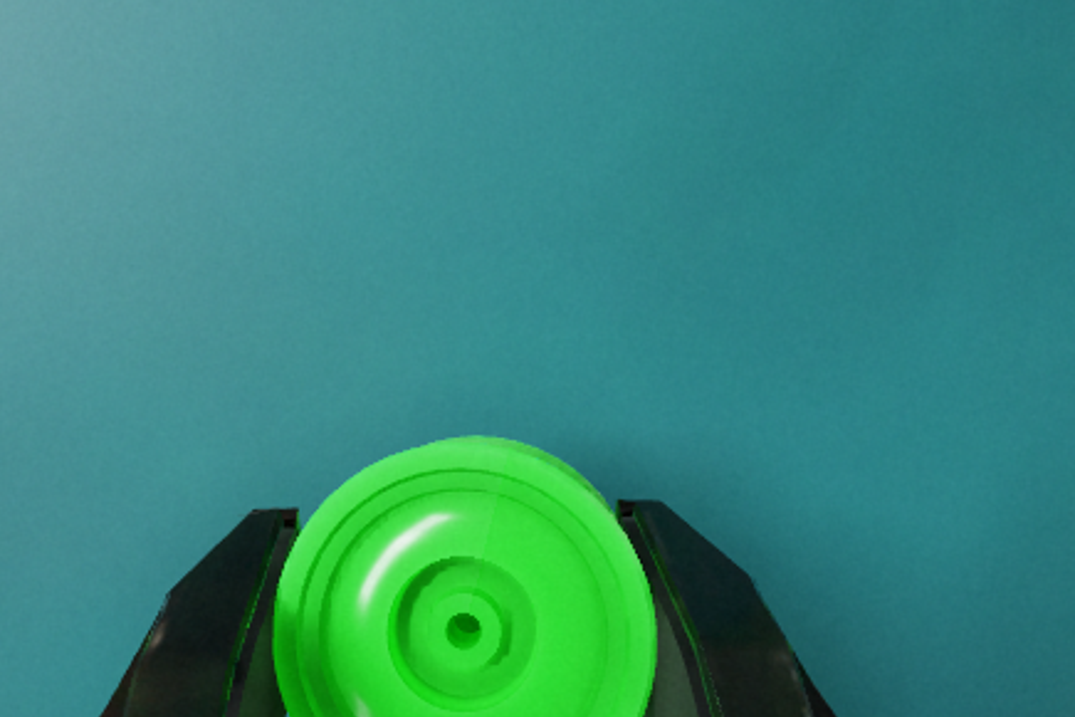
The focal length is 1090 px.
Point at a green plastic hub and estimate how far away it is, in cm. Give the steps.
Location: (441, 708)
Endpoints: (274, 629), (654, 629)
Size in the image = 654 - 274 = 380 px
Actual size: about 3.3 cm
Distance = focal length * actual size / size in the image = 1090 * 3.3 / 380 = 9.5 cm
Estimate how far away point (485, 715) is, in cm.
9.6
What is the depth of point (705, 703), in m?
0.08
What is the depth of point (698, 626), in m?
0.09
